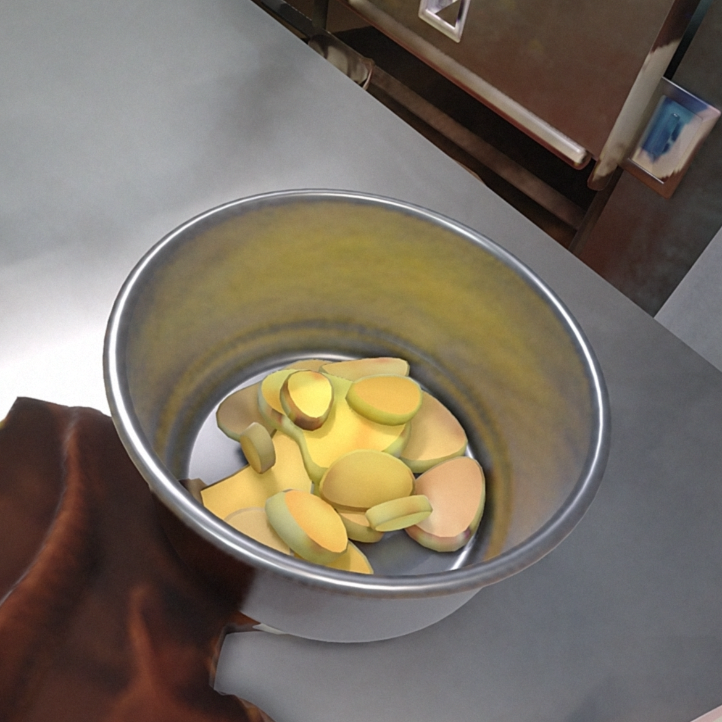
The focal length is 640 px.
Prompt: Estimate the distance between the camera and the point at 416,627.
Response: Roughly 202mm

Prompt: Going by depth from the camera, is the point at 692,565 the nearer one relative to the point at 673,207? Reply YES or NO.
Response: YES

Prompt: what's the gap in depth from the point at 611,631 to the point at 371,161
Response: Roughly 179mm

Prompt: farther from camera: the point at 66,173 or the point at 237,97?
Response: The point at 237,97

